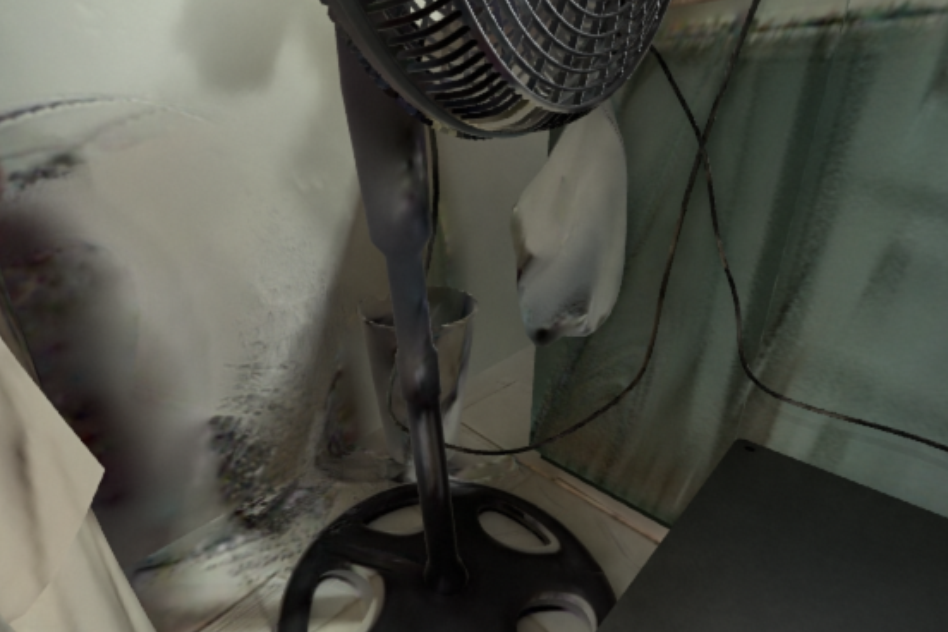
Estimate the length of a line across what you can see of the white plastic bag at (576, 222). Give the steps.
Real size ≈ 17.3 cm
Endpoints: (510, 222), (626, 222)
Size in the image = 626 − 510 = 116 px
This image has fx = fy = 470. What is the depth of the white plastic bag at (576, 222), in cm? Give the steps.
Depth = focal length × real size ÷ size in the image = 470 × 17.3 ÷ 116 = 70.1 cm
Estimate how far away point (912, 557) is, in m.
0.473
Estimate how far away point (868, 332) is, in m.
0.542
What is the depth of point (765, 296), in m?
0.608
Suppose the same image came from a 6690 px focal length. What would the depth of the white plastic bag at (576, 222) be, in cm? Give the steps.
Depth = focal length × real size ÷ size in the image = 6690 × 17.3 ÷ 116 = 997.7 cm
